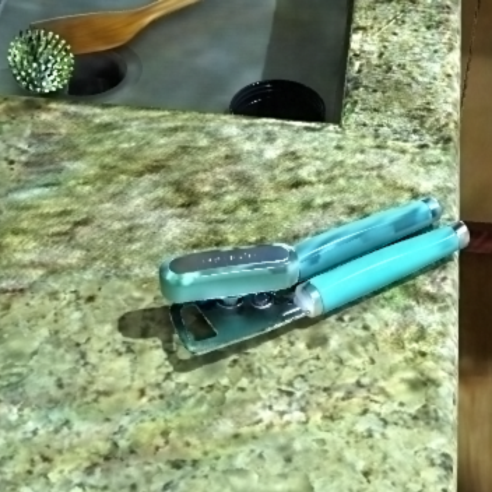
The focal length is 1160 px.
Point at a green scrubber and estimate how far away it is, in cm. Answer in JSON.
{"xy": [38, 66], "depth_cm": 116.5}
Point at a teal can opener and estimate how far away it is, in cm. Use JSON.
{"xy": [231, 281], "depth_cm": 72.0}
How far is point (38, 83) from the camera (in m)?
1.147
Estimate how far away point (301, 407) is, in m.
0.705
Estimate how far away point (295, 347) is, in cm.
73.7
